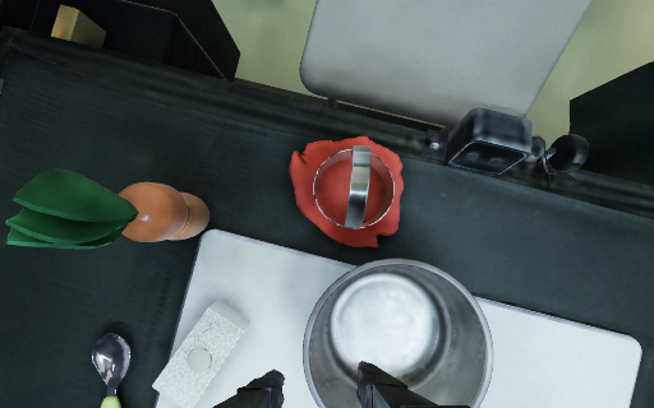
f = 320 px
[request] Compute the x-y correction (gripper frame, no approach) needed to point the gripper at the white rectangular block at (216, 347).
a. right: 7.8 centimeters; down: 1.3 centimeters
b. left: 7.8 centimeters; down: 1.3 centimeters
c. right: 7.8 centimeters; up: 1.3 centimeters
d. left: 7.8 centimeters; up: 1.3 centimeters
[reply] b
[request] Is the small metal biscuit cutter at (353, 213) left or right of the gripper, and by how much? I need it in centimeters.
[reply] right: 1.8 centimeters
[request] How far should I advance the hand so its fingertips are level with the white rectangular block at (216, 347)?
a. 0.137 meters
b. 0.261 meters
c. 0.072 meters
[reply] c
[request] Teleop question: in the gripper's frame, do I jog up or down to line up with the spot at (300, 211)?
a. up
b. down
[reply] a
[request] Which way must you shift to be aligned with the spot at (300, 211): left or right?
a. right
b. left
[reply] b
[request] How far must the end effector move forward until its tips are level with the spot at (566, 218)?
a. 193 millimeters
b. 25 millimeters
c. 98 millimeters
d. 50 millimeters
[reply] c
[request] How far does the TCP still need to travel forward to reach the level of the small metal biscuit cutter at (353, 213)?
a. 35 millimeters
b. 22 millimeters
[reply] b
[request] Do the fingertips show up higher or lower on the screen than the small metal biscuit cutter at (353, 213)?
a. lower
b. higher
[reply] a
